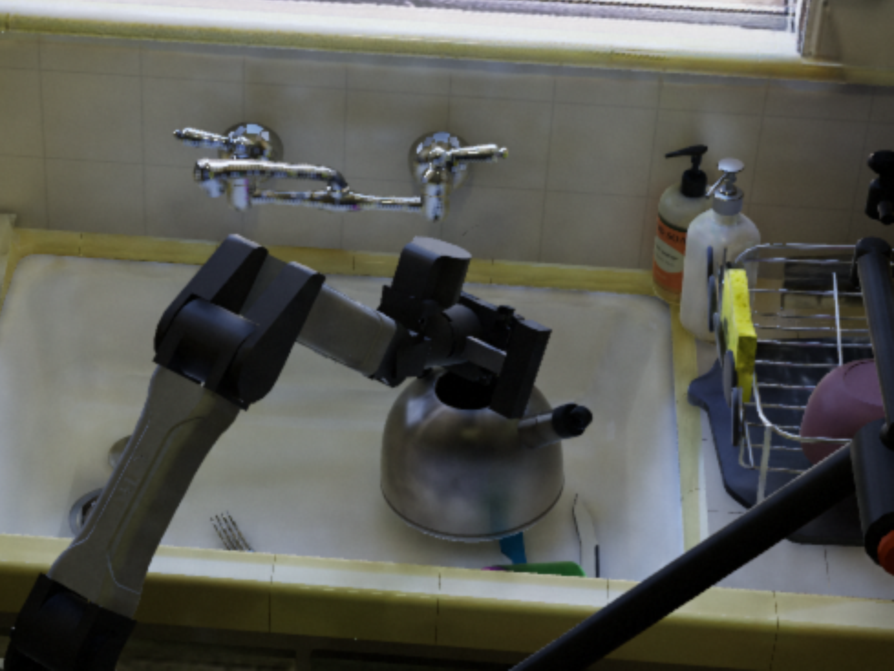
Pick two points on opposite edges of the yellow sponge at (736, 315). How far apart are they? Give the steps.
True size ≈ 13.8 cm
Edges: (727, 261), (750, 396)
Size in pixels = √((750 − 727)² + (396 − 261)²) = 137 px
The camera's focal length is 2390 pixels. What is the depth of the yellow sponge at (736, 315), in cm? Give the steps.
Depth = focal length × true size ÷ size in pixels = 2390 × 13.8 ÷ 137 = 240.7 cm
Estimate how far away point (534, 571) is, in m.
2.350
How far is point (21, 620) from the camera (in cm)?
192.6
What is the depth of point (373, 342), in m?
2.113
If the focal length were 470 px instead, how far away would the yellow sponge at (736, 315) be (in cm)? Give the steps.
Depth = focal length × true size ÷ size in pixels = 470 × 13.8 ÷ 137 = 47.3 cm
